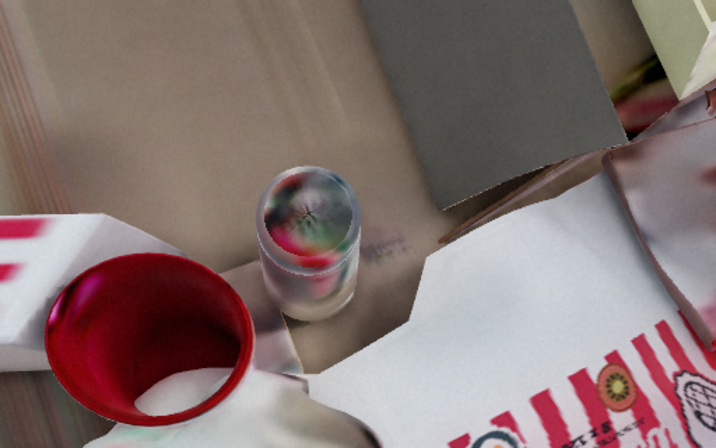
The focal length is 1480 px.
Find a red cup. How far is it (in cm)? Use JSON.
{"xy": [118, 322], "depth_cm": 88.6}
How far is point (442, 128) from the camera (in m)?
0.947
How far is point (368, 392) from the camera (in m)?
0.866
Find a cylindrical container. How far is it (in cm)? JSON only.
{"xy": [318, 237], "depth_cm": 81.1}
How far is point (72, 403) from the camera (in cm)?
92.0
